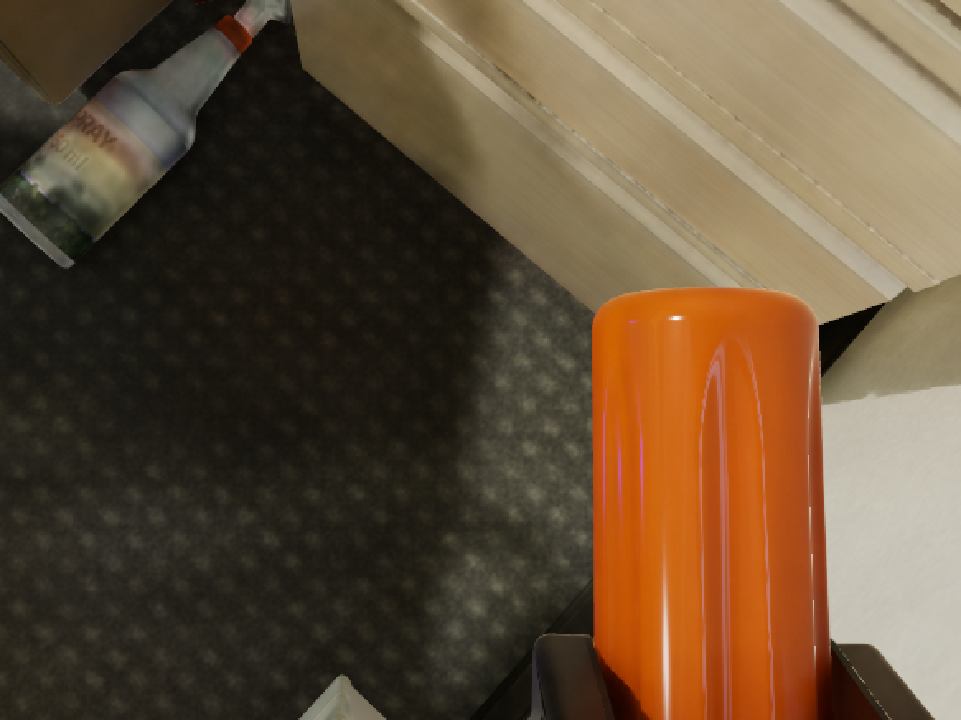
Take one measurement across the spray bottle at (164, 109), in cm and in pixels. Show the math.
True span ≈ 7.8 cm
Edge pixels: (124, 70), (194, 138)
Span in the image = sqrt((194 - 124)^2 + (138 - 70)^2) = 98 px
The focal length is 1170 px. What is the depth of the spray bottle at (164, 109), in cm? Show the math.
Distance from the camera = focal length * true span / span in the image = 1170 * 7.8 / 98 = 93.1 cm
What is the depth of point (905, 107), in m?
0.400
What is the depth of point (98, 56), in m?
0.903
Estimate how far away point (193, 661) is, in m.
0.956
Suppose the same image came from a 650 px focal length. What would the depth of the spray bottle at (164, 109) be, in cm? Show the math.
Distance from the camera = focal length * true span / span in the image = 650 * 7.8 / 98 = 51.7 cm
